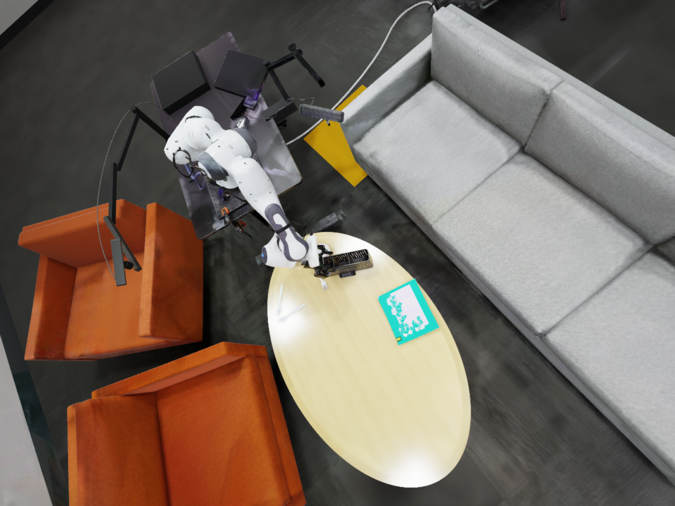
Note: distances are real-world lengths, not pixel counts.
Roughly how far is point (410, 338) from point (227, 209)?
1.053 meters

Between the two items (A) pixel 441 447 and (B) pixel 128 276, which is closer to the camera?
(A) pixel 441 447

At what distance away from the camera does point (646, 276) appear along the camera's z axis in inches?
57.99

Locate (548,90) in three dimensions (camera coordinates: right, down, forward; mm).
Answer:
(861, -661, 1453)

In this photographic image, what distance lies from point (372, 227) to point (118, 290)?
1.636 meters

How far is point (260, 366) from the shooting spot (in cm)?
195.2

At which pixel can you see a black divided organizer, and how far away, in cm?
(345, 271), 168.7 cm

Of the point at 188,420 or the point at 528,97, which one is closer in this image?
the point at 528,97

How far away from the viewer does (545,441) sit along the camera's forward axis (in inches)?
68.66

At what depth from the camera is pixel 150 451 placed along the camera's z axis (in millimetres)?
1737

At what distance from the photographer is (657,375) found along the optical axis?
4.449 feet

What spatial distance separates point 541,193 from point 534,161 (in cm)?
18.0

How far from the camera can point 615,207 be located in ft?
4.959

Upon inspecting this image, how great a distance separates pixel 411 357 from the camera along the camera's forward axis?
59.90 inches

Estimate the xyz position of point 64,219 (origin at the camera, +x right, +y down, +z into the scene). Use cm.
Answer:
(-154.4, -18.9, 201.5)

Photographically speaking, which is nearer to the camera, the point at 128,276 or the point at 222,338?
the point at 128,276

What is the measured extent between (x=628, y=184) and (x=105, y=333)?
273.0cm

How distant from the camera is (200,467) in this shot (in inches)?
68.08
